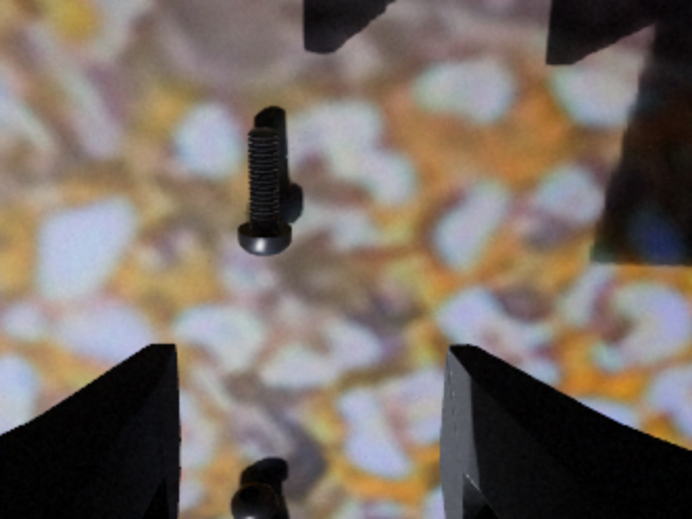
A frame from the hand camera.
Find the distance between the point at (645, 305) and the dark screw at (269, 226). A string stretched from the point at (645, 305) to the dark screw at (269, 226) would measure 52 millimeters.
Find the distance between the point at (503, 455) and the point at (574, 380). A string stretched from the point at (503, 455) to the point at (574, 380) would measure 79 millimeters.
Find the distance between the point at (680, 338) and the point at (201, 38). A string stretched from the point at (680, 338) to the point at (201, 38) would measure 76 millimeters.
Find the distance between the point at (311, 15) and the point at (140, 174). A string stretched from the point at (311, 15) to the point at (140, 174) would measure 31 millimeters.
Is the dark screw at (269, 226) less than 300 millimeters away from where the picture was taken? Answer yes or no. Yes
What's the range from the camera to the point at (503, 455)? In camera coordinates, the point at (503, 455) has a depth of 95 millimeters.
